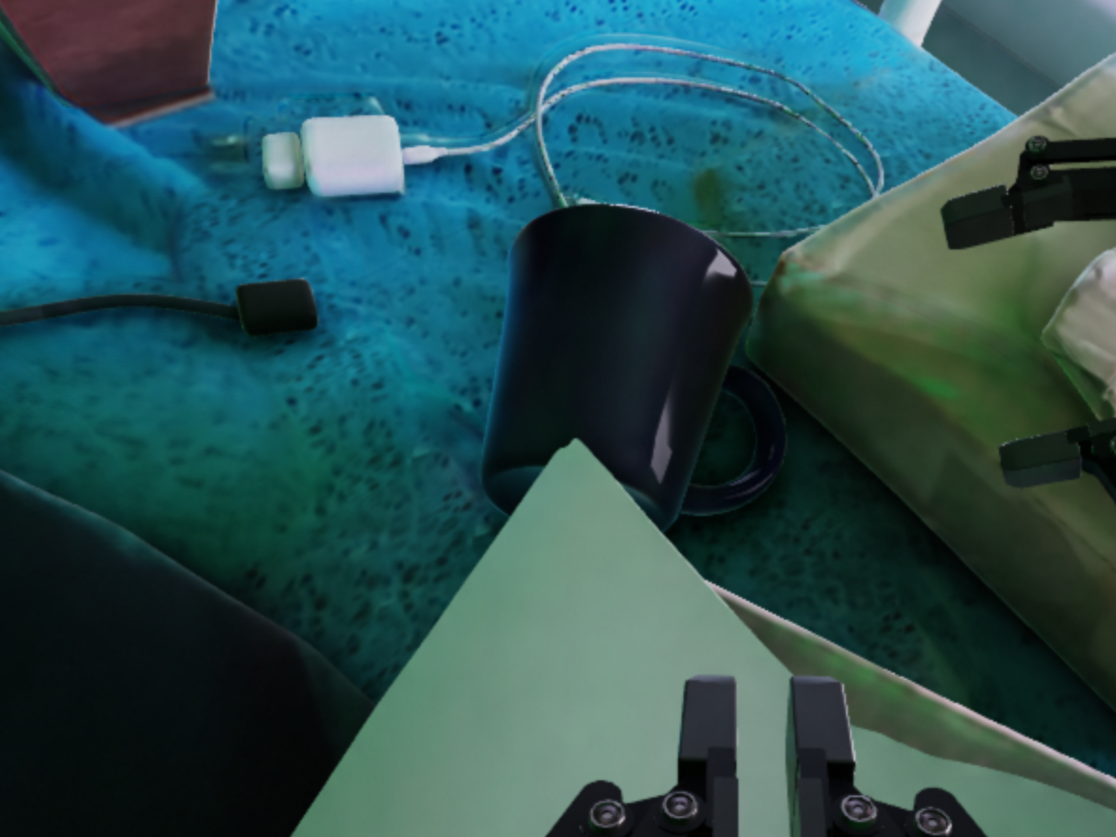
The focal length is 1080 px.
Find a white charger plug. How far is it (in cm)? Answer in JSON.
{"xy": [369, 144], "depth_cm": 49.4}
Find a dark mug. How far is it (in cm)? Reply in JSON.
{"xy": [603, 367], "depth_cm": 36.9}
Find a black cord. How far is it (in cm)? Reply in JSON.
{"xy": [295, 295], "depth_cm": 44.6}
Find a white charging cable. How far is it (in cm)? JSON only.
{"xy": [408, 153], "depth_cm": 50.6}
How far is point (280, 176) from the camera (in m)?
0.485
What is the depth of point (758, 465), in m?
0.437
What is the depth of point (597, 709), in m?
0.288
